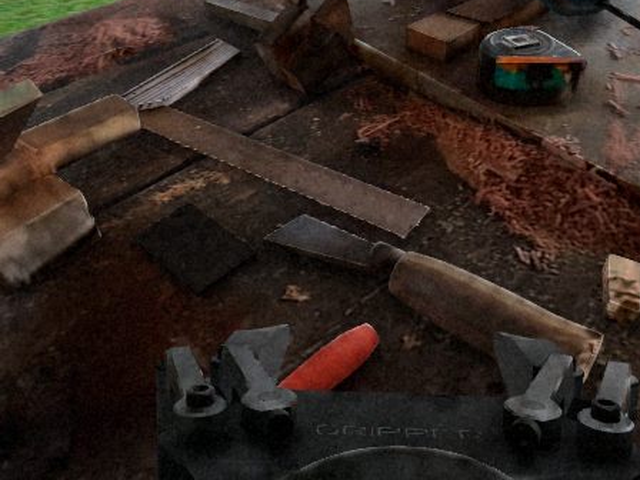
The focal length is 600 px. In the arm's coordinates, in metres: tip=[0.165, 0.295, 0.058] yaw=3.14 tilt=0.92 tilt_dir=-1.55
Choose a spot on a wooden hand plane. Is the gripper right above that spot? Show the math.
Wooden hand plane: pixel (32, 249)
Where the gripper would land: (391, 466)
Error right in the picture: about -0.242 m
Error up in the picture: about 0.134 m
Picture right, in the arm's axes = (cos(yaw), sin(yaw)) = (cos(3.14), sin(3.14)) = (-1.000, 0.002)
Picture up, in the arm's axes = (-sin(yaw), cos(yaw)) = (-0.002, -1.000)
Move = error right * picture right + error up * picture up = -0.242 * (-1.000, 0.002) + 0.134 * (-0.002, -1.000) = (0.242, -0.134) m
New position = tip + move = (0.165, 0.295) + (0.242, -0.134) = (0.407, 0.161) m
Distance to move = sqrt(0.242^2 + (-0.134)^2) = 0.277 m
Lined up (within 0.02 m)? 0.277 >= 0.02, so no
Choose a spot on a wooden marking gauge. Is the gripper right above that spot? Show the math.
Wooden marking gauge: pixel (287, 52)
Where the gripper would land: (391, 466)
Error right in the picture: about -0.101 m
Error up in the picture: about 0.379 m
Picture right, in the arm's axes = (cos(yaw), sin(yaw)) = (cos(3.14), sin(3.14)) = (-1.000, 0.002)
Picture up, in the arm's axes = (-sin(yaw), cos(yaw)) = (-0.002, -1.000)
Move = error right * picture right + error up * picture up = -0.101 * (-1.000, 0.002) + 0.379 * (-0.002, -1.000) = (0.100, -0.379) m
New position = tip + move = (0.165, 0.295) + (0.100, -0.379) = (0.265, -0.084) m
Distance to move = sqrt(0.100^2 + (-0.379)^2) = 0.392 m
Lined up (within 0.02 m)? 0.392 >= 0.02, so no
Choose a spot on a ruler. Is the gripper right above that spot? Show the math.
Ruler: pixel (402, 222)
Where the gripper would land: (391, 466)
Error right in the picture: about 0.007 m
Error up in the picture: about 0.185 m
Picture right, in the arm's axes = (cos(yaw), sin(yaw)) = (cos(3.14), sin(3.14)) = (-1.000, 0.002)
Picture up, in the arm's axes = (-sin(yaw), cos(yaw)) = (-0.002, -1.000)
Move = error right * picture right + error up * picture up = 0.007 * (-1.000, 0.002) + 0.185 * (-0.002, -1.000) = (-0.007, -0.185) m
New position = tip + move = (0.165, 0.295) + (-0.007, -0.185) = (0.158, 0.110) m
Distance to move = sqrt((-0.007)^2 + (-0.185)^2) = 0.185 m
Lined up (within 0.02 m)? 0.185 >= 0.02, so no
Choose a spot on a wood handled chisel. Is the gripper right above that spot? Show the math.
Wood handled chisel: pixel (453, 299)
Where the gripper would land: (391, 466)
Error right in the picture: about 0.036 m
Error up in the picture: about 0.086 m
Picture right, in the arm's axes = (cos(yaw), sin(yaw)) = (cos(3.14), sin(3.14)) = (-1.000, 0.002)
Picture up, in the arm's axes = (-sin(yaw), cos(yaw)) = (-0.002, -1.000)
Move = error right * picture right + error up * picture up = 0.036 * (-1.000, 0.002) + 0.086 * (-0.002, -1.000) = (-0.036, -0.086) m
New position = tip + move = (0.165, 0.295) + (-0.036, -0.086) = (0.129, 0.209) m
Distance to move = sqrt((-0.036)^2 + (-0.086)^2) = 0.093 m
Lined up (within 0.02 m)? 0.093 >= 0.02, so no
